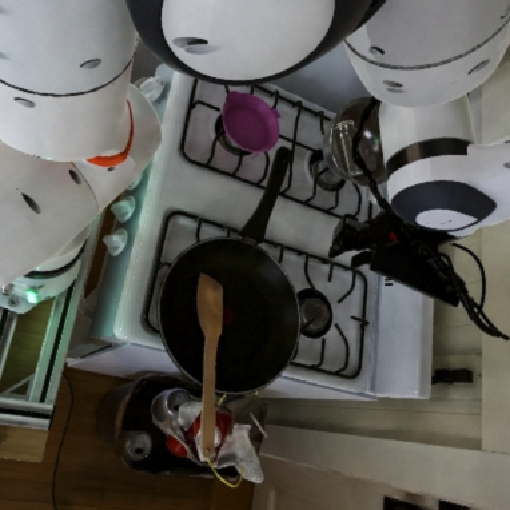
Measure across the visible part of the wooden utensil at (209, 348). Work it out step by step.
Real size ≈ 29.5 cm
Opposite edges: (209, 276), (209, 456)
Size in pixels = 456 − 276 = 180 px
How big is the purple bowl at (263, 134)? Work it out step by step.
Real size ≈ 12.0 cm
Opposite edges: (221, 114), (278, 131)
Size in pixels = √((278 − 221)² + (131 − 114)²) = 59 px
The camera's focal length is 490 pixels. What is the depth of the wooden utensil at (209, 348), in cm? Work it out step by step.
Depth = focal length × real size / size in pixels = 490 × 29.5 / 180 = 80.3 cm
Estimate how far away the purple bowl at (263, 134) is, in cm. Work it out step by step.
Depth = focal length × real size / size in pixels = 490 × 12.0 / 59 = 99.7 cm
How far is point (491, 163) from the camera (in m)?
0.491
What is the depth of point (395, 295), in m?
1.005
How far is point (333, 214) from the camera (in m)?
1.047
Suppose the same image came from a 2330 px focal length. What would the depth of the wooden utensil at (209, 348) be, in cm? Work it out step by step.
Depth = focal length × real size / size in pixels = 2330 × 29.5 / 180 = 381.9 cm
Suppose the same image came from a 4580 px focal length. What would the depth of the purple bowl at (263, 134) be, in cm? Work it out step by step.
Depth = focal length × real size / size in pixels = 4580 × 12.0 / 59 = 931.5 cm
